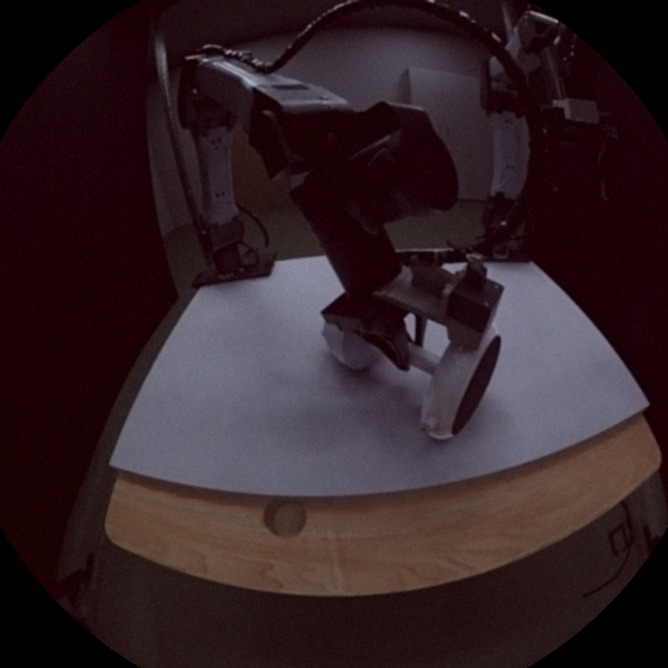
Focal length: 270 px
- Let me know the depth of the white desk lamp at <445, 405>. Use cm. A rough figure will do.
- about 18 cm
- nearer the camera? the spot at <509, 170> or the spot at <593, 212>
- the spot at <509, 170>
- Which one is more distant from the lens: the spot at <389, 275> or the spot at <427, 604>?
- the spot at <427, 604>
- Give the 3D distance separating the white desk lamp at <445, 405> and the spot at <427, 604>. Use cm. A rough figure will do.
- about 72 cm
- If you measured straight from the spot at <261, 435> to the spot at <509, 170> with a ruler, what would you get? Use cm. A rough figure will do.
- about 63 cm
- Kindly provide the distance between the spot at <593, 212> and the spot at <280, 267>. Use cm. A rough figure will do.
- about 144 cm
